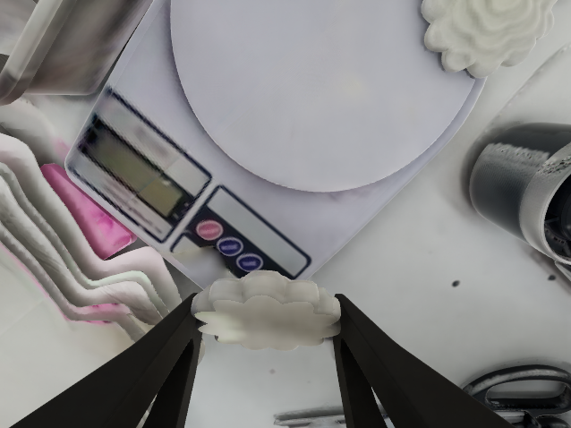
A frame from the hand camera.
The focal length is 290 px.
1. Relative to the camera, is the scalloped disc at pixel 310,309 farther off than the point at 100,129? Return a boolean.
False
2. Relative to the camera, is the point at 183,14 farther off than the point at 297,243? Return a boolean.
False
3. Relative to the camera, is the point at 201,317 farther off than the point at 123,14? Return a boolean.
False
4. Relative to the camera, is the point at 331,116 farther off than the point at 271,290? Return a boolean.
True
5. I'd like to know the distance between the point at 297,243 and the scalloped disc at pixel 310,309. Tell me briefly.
About 3.1 in, straight-line.
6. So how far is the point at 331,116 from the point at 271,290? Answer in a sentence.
The distance is about 3.4 in.
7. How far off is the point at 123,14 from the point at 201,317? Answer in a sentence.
The distance is about 6.0 in.
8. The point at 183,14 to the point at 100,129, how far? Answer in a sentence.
I'd say 2.9 in.
